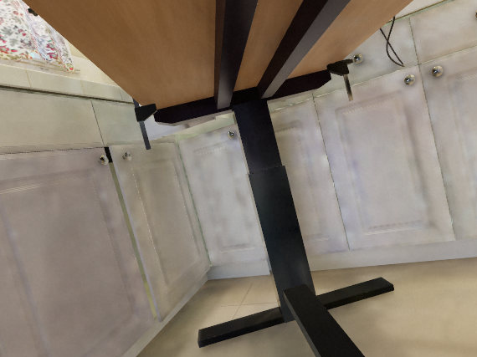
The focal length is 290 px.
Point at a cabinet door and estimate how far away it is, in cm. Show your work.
Pixel: (377, 128)
Edge pixels: (366, 82), (400, 245)
Size in pixels = √((400 − 366)² + (245 − 82)²) = 167 px
True size ≈ 59.3 cm
Depth = focal length × true size ÷ size in pixels = 290 × 59.3 ÷ 167 = 103.0 cm
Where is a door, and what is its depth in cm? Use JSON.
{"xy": [28, 278], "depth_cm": 64.3}
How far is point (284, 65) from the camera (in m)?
0.61
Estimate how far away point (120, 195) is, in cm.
146.7
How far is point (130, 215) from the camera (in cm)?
93.4
